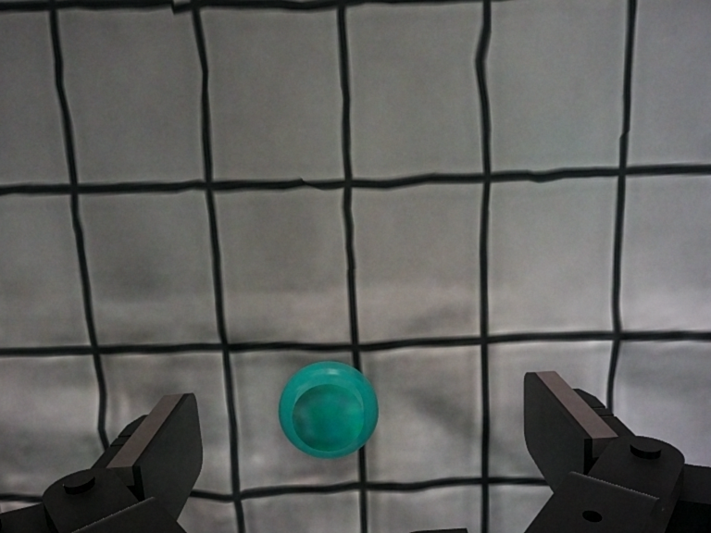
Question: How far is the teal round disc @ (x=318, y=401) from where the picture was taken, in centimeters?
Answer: roughly 15.3 cm

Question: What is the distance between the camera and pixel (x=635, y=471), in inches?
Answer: roughly 3.6 in

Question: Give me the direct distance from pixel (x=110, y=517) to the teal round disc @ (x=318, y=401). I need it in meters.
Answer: roughly 0.078 m

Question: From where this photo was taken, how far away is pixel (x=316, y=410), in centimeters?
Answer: roughly 15.3 cm

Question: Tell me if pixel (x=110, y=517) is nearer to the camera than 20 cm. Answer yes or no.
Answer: yes

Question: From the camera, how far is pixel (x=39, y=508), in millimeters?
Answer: roughly 100 mm

